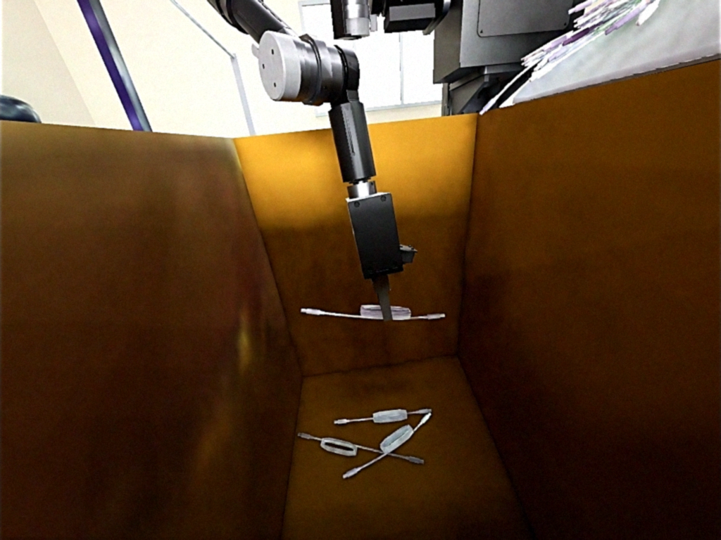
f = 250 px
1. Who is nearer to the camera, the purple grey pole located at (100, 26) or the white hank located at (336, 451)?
white hank
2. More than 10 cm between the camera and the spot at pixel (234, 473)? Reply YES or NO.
YES.
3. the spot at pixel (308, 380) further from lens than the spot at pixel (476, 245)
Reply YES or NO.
YES.
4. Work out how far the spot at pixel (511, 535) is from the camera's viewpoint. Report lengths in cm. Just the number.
37.4
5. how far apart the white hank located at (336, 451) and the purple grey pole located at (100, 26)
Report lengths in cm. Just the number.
113.7
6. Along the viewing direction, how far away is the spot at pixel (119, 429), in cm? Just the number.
16.5
